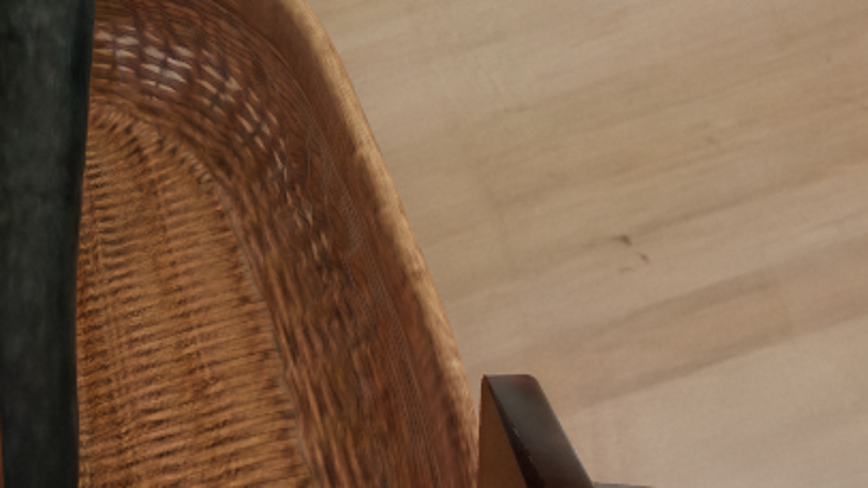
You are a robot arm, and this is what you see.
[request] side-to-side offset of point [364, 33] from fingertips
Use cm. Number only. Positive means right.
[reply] 4.1
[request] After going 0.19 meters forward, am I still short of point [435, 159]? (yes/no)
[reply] yes
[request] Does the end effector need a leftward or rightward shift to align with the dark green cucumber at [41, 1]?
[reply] left
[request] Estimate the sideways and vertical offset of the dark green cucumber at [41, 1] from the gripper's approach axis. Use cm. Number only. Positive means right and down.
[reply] (-6.7, -4.5)
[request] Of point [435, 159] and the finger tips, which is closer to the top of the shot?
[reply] point [435, 159]
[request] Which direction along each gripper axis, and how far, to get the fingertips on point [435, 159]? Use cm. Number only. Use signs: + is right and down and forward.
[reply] (6.3, 1.5, 26.9)
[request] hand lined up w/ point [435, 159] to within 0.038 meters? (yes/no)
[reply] no
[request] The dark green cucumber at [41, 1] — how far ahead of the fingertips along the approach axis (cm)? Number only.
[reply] 22.2
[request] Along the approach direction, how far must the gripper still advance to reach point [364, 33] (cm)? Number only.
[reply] 31.5
